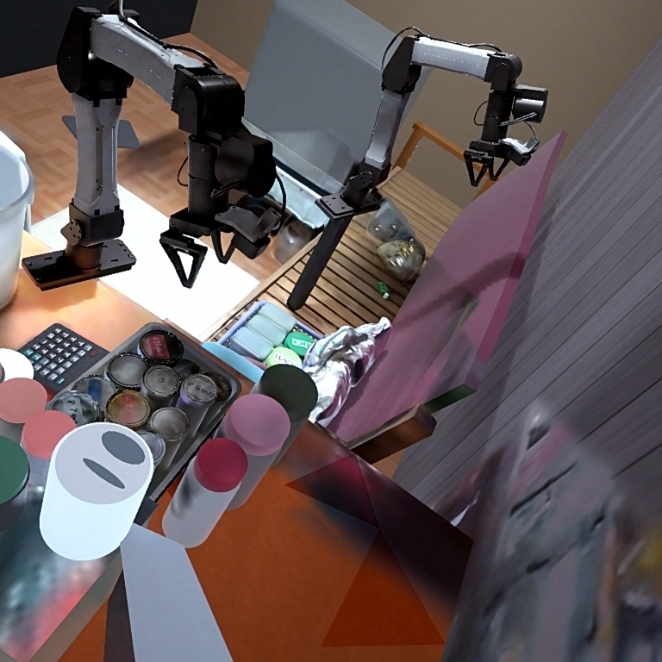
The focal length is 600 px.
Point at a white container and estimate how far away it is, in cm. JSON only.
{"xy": [102, 465], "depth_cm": 55.2}
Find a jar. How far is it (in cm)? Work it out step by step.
Position in the image: (190, 502)
Endpoints: (181, 479), (227, 505)
Size in the image = sqrt((227 - 181)^2 + (505 - 479)^2) = 53 px
Real size: about 7.0 cm
Distance = focal length * real size / size in the image = 600 * 7.0 / 53 = 79.2 cm
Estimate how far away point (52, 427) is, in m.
0.605
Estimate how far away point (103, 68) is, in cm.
88.0
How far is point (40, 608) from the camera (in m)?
0.563
